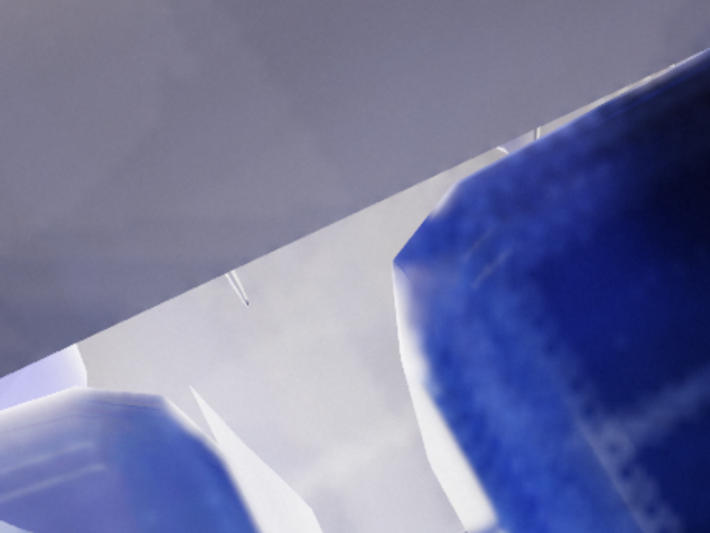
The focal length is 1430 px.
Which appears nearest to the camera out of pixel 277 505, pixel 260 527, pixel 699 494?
pixel 699 494

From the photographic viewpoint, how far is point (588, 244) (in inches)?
5.50

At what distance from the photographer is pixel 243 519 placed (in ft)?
0.49

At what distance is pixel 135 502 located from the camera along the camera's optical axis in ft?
0.46

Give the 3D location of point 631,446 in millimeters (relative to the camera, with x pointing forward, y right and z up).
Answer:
(133, 26, -17)

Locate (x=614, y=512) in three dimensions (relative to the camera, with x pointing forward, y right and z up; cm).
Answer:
(13.3, 2.4, -2.3)

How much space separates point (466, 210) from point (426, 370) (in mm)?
17

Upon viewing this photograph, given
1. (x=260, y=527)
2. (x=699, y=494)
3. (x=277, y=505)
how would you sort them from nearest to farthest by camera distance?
(x=699, y=494) < (x=260, y=527) < (x=277, y=505)

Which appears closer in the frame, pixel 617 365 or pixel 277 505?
pixel 617 365

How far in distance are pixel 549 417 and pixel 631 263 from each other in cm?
1.7

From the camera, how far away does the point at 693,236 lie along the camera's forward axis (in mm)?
139

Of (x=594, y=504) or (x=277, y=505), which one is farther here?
(x=277, y=505)

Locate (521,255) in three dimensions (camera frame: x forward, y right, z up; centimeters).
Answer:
(14.0, 1.6, 0.1)

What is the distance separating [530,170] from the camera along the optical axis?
147 millimetres

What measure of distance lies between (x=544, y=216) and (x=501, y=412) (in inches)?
0.78

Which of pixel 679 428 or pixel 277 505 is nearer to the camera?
pixel 679 428

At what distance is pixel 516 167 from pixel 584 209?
10 millimetres

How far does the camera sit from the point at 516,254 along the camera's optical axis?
141mm

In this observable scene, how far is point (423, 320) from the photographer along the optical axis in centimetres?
14.6

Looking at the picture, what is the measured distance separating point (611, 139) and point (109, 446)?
6.0 cm

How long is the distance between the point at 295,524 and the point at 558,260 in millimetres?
66

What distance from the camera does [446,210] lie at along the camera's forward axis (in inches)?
5.89

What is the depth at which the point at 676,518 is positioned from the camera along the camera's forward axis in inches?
5.14
